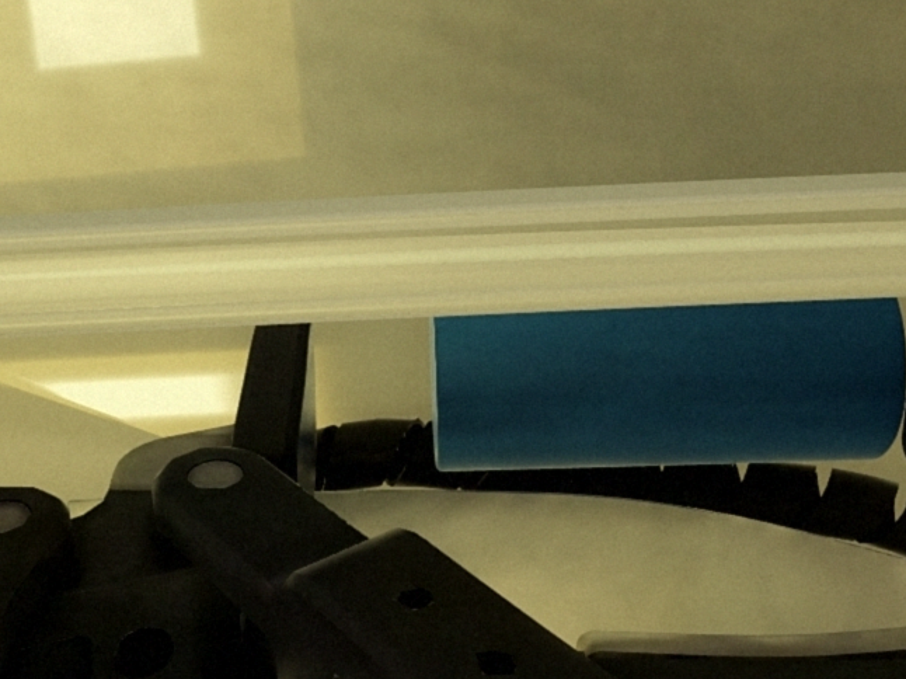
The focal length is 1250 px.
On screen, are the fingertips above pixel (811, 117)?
no

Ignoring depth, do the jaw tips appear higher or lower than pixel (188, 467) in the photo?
higher

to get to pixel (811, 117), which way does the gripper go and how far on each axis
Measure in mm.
33 mm right, 27 mm up, 21 mm forward

